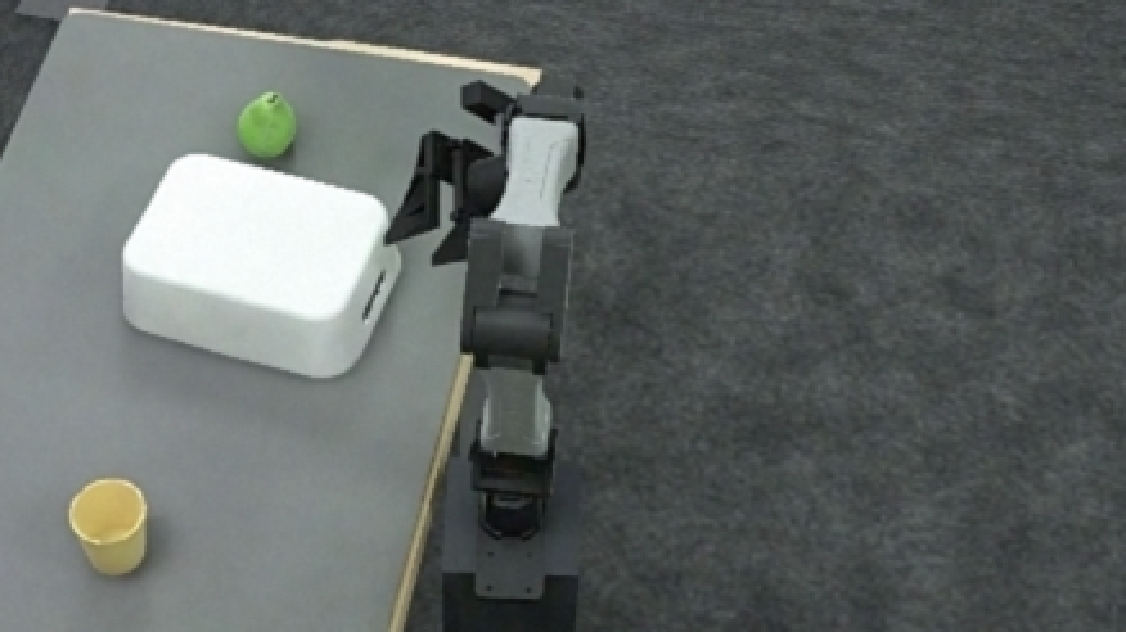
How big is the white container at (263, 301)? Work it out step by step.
Actual size ≈ 29.0 cm
Opposite edges: (132, 233), (387, 297)
Size in pixels = √((387 - 132)² + (297 - 233)²) = 263 px
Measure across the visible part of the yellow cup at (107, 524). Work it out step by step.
Actual size ≈ 9.2 cm
Opposite edges: (107, 481), (107, 572)
Size in pixels = 572 - 481 = 91 px
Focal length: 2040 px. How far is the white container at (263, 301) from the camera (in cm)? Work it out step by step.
Distance = focal length × actual size / size in pixels = 2040 × 29.0 / 263 = 224.9 cm
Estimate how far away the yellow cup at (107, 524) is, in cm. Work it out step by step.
Distance = focal length × actual size / size in pixels = 2040 × 9.2 / 91 = 206.2 cm
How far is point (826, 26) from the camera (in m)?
3.744
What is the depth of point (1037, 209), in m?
3.461
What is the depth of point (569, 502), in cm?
213.9
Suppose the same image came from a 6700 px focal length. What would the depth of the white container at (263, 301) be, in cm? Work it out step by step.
Distance = focal length × actual size / size in pixels = 6700 × 29.0 / 263 = 738.8 cm
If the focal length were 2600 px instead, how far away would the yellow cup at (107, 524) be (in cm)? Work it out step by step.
Distance = focal length × actual size / size in pixels = 2600 × 9.2 / 91 = 262.9 cm
